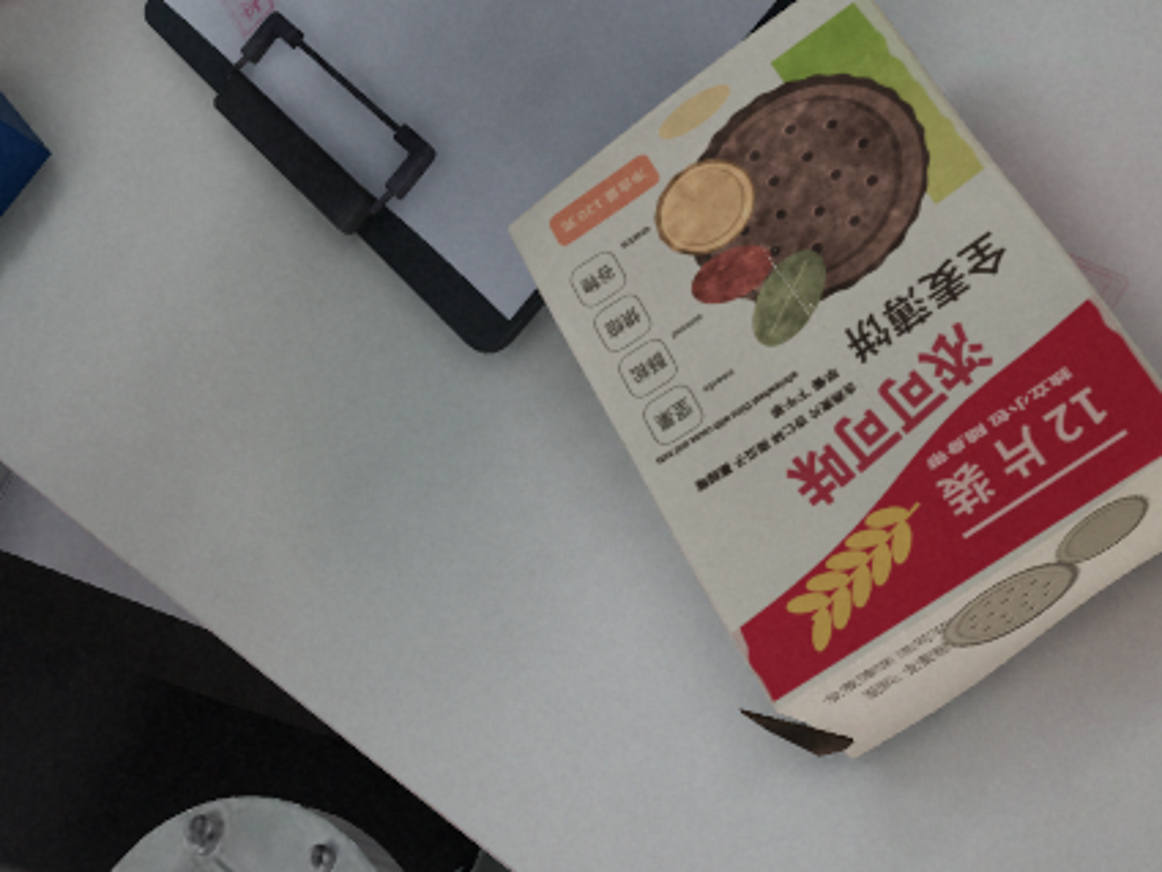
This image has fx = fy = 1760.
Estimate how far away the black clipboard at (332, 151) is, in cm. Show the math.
True size ≈ 3.5 cm
Edges: (293, 184), (382, 110)
Size in the image = √((382 − 293)² + (184 − 110)²) = 116 px
Distance from the camera = focal length × true size / size in the image = 1760 × 3.5 / 116 = 53.1 cm
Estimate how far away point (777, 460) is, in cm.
37.9
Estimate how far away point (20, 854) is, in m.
0.888
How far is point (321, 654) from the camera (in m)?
0.492
